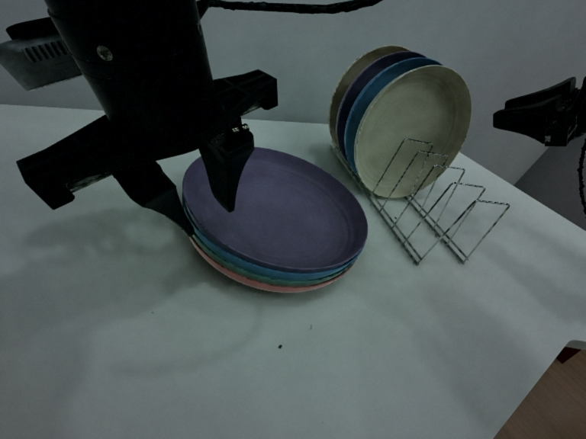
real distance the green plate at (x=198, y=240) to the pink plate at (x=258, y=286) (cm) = 6.5
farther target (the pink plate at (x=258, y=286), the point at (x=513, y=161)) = point at (x=513, y=161)
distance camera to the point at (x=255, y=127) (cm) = 54.9
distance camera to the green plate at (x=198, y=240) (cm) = 24.5
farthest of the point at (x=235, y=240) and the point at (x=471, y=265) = point at (x=471, y=265)
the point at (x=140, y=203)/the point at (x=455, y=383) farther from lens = point at (x=455, y=383)
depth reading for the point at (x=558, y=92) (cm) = 35.8
